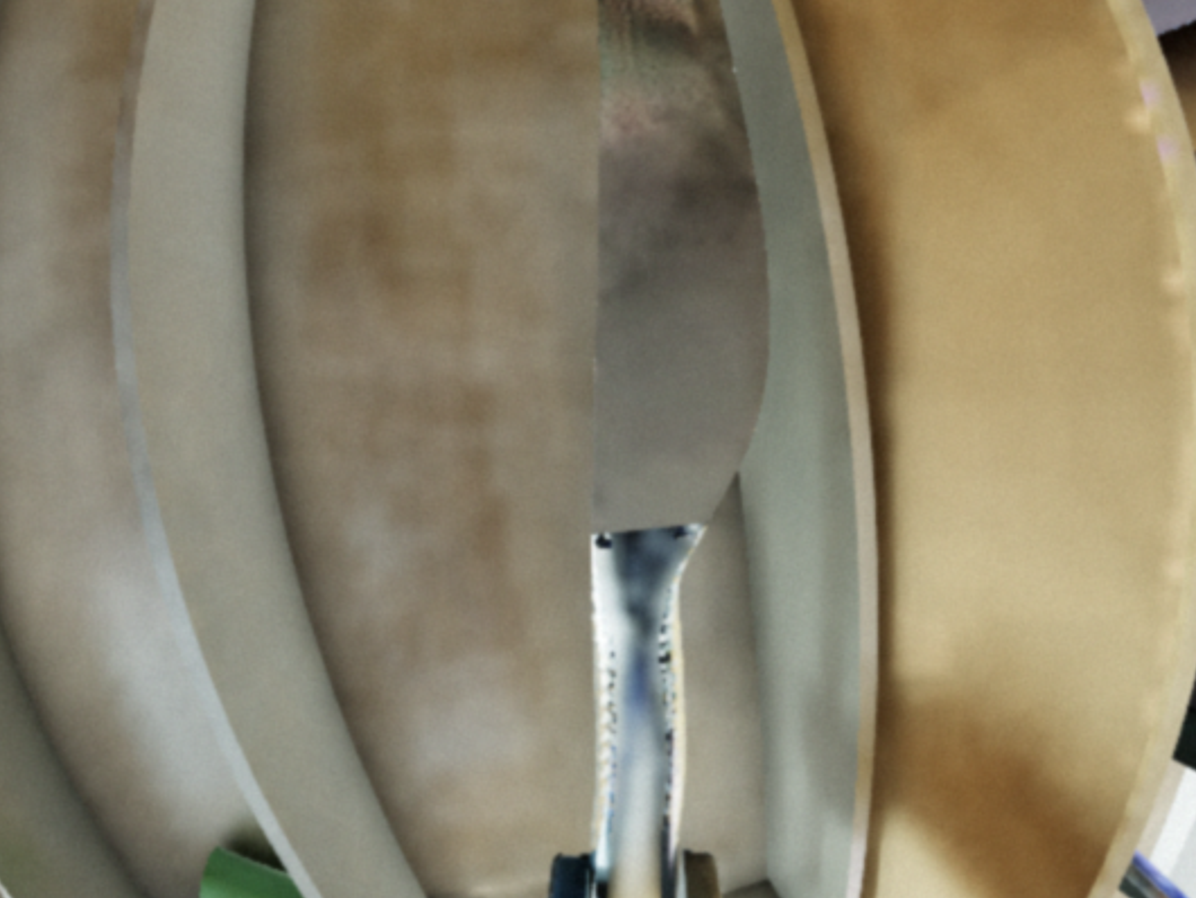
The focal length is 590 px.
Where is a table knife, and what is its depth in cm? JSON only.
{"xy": [653, 109], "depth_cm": 6.5}
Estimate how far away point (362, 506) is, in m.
0.121
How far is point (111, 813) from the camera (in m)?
0.108
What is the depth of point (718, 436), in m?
0.073
